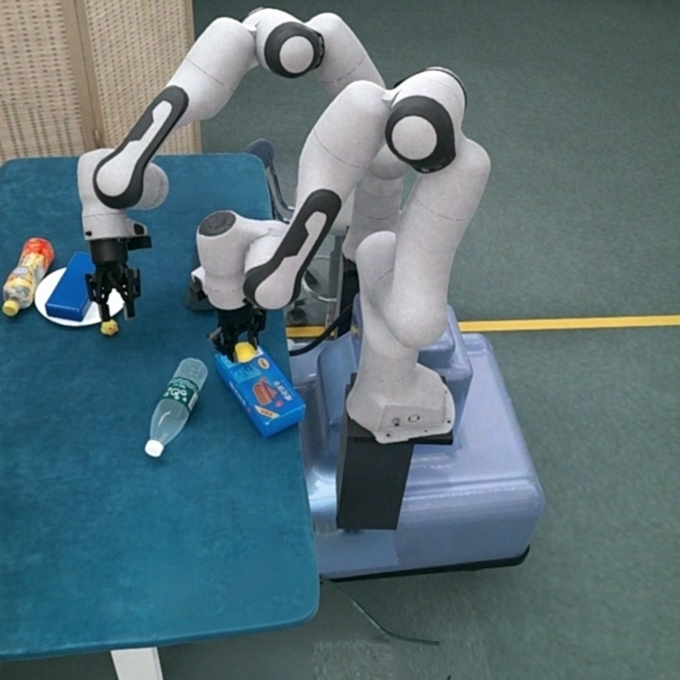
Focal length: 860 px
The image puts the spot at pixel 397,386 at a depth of 5.4 ft.
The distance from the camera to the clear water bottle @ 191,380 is 5.7 ft.
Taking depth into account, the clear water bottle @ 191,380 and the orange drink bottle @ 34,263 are 1.7 ft apart.
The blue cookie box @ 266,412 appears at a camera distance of 5.6 ft.
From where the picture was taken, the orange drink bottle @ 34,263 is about 6.4 ft away.
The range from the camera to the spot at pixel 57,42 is 7.4 ft.
